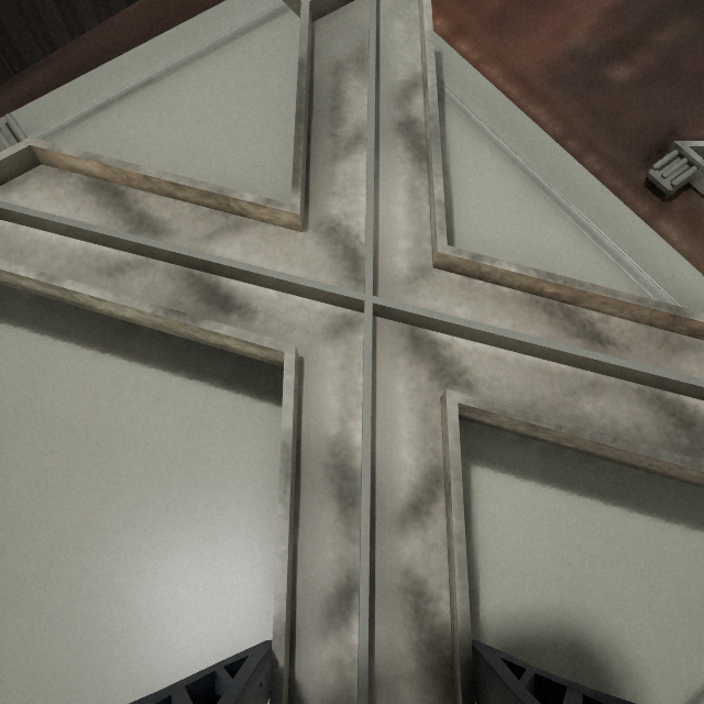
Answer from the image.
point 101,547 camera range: 0.154m
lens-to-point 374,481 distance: 0.123m
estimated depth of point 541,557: 0.153m
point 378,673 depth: 0.110m
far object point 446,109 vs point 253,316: Point 446,109
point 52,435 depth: 0.164m
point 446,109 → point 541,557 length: 0.131m
